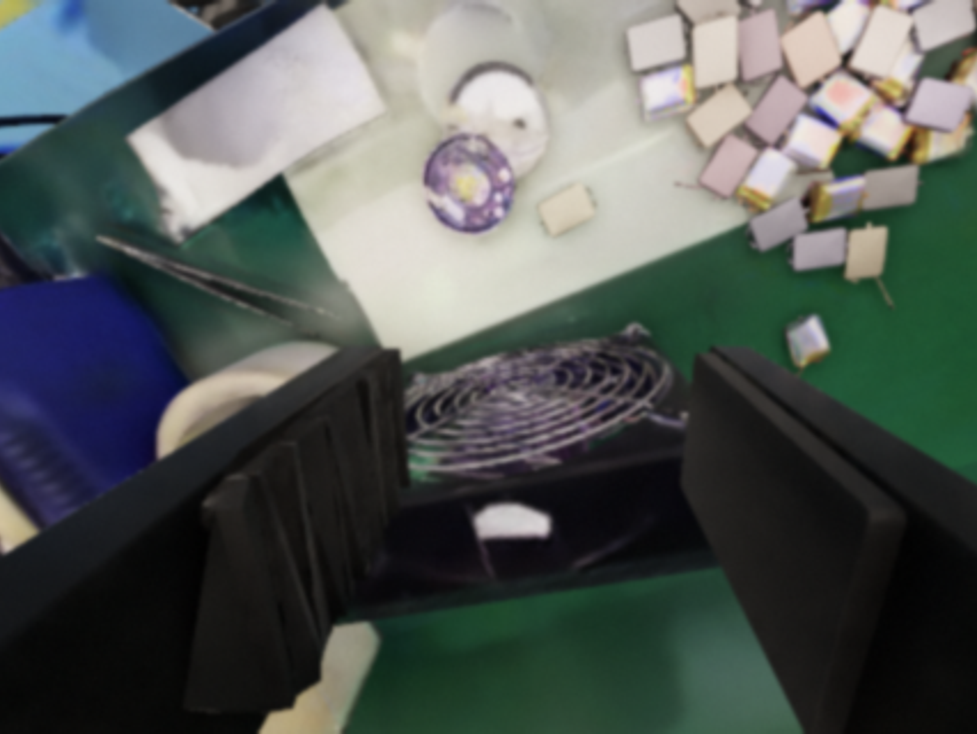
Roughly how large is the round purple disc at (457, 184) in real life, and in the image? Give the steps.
Physical size ≈ 4.3 cm
Opposite edges: (421, 184), (513, 184)
Apparent size = 513 - 421 = 92 px
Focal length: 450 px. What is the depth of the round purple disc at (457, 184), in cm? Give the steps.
Depth = focal length · physical size / apparent size = 450 · 4.3 / 92 = 21.0 cm
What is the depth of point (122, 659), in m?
0.032
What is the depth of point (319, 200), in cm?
22.3
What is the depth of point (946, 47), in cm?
19.4
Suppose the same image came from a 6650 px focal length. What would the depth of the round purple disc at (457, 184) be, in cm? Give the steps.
Depth = focal length · physical size / apparent size = 6650 · 4.3 / 92 = 310.8 cm
